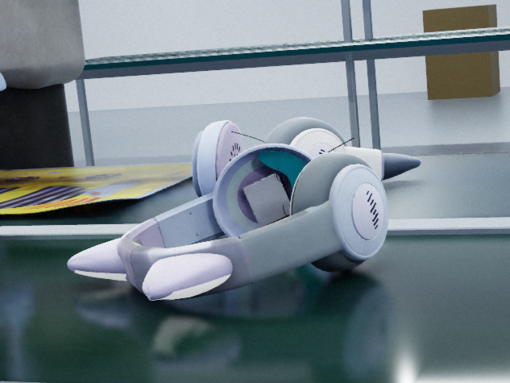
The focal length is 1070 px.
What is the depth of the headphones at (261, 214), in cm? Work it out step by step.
Physical size: about 22.6 cm
Opposite edges: (96, 245), (384, 192)
Apparent size = sqrt((384 - 96)^2 + (245 - 192)^2) = 293 px
Distance = focal length * physical size / apparent size = 1070 * 22.6 / 293 = 82.5 cm
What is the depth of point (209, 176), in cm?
104.2
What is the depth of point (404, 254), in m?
0.84
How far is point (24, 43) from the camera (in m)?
1.51
